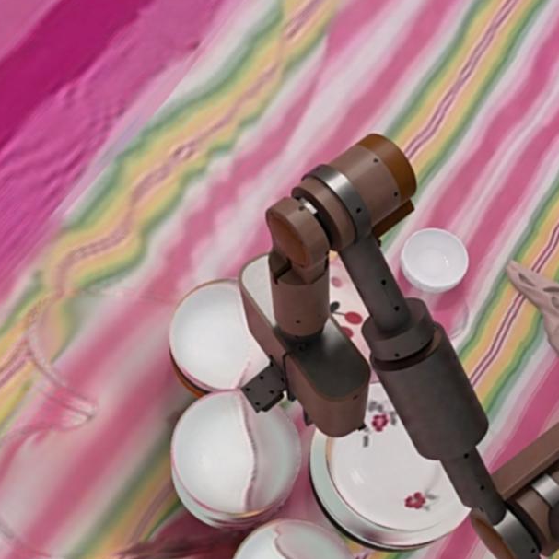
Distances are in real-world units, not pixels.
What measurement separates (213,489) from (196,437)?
0.056 m

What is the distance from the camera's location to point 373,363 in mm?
739

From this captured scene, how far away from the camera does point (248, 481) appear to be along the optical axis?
1.030 metres

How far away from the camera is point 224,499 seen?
1.014m

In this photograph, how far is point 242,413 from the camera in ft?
3.448

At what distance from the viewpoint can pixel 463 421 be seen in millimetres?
739

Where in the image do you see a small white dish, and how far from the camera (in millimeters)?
[448, 262], 1215 millimeters

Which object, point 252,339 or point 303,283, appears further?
point 252,339

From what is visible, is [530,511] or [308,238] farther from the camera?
[530,511]

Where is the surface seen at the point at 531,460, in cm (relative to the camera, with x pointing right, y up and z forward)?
(20.1, -14.5, 80.8)

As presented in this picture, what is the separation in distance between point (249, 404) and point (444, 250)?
1.095 ft

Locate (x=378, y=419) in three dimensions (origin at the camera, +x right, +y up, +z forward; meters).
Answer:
(0.106, -0.151, 1.082)

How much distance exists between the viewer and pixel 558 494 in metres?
0.798

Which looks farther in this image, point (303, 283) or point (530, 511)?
point (530, 511)

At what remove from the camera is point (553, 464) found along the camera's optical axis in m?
0.820

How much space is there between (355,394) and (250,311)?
120 mm

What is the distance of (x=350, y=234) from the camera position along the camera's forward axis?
0.671 meters

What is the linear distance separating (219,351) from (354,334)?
6.04 inches
